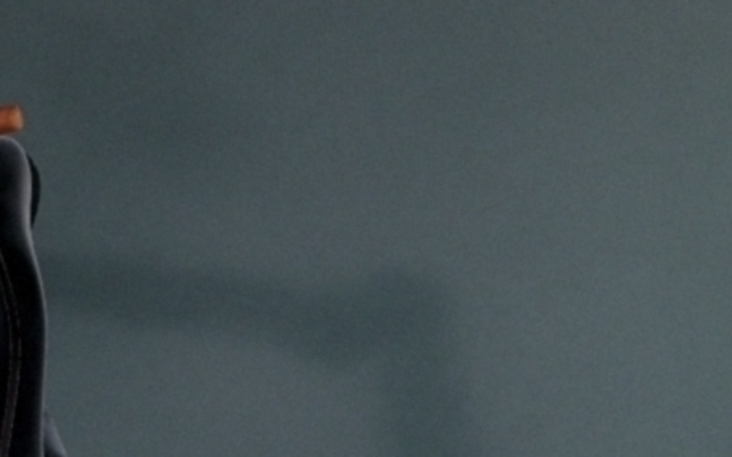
<question>What distance is the surface at column 477, row 213 from the camera at?
[a] 10.05 metres [b] 5.50 metres</question>
<answer>[b]</answer>
<question>Depth estimate for the surface at column 106, row 308, please.
[a] 1.32 metres [b] 10.70 metres [c] 2.65 metres [d] 5.32 metres</question>
<answer>[d]</answer>
<question>The surface at column 644, row 262 — depth?
[a] 5.49 metres [b] 10.19 metres</question>
<answer>[a]</answer>
<question>What's the distance from my viewpoint to the surface at column 128, row 60?
[a] 3.63 metres [b] 5.58 metres</question>
<answer>[b]</answer>
<question>How far does the camera sit from the surface at column 38, row 185?
[a] 5.24 metres [b] 7.51 metres [c] 10.77 metres</question>
<answer>[a]</answer>
<question>The surface at column 590, row 401 is how far from the camera?
[a] 5.34 metres [b] 10.81 metres</question>
<answer>[a]</answer>
